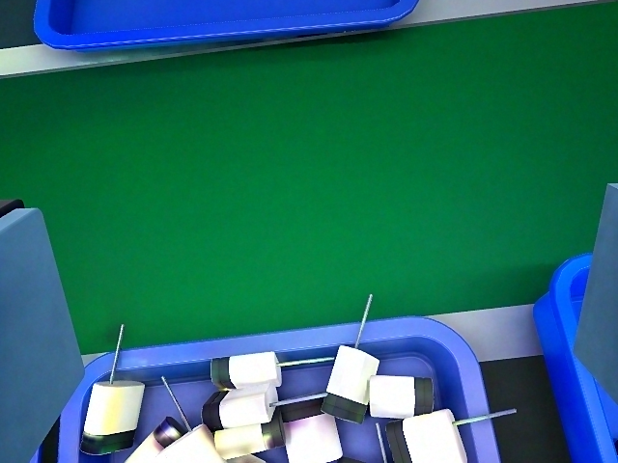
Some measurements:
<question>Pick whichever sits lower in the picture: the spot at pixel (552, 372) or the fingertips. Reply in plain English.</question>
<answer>The spot at pixel (552, 372) is lower in the picture.</answer>
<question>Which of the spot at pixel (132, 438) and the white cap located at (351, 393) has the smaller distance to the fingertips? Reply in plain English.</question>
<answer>Looking at the spot at pixel (132, 438) and the white cap located at (351, 393), the one closer to the robot's fingers is the white cap located at (351, 393).</answer>
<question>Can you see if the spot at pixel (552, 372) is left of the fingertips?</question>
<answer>nope</answer>
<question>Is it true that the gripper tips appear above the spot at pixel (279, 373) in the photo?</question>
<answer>Yep.</answer>
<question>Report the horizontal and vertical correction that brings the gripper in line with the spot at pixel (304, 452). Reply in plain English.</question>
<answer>To aim the arm at the spot at pixel (304, 452), jog it 3 millimetres left and 248 millimetres down.</answer>
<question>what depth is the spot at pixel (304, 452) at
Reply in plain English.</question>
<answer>The camera's distance to the spot at pixel (304, 452) comes out to 346 millimetres.</answer>
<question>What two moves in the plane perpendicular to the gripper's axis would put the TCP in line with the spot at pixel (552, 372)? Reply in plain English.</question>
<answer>The alignment correction needed for the spot at pixel (552, 372) in the tool frame is 189 millimetres right and 204 millimetres down.</answer>
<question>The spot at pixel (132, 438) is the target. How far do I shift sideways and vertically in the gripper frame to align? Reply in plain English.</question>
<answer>The alignment correction needed for the spot at pixel (132, 438) in the tool frame is 136 millimetres left and 253 millimetres down.</answer>
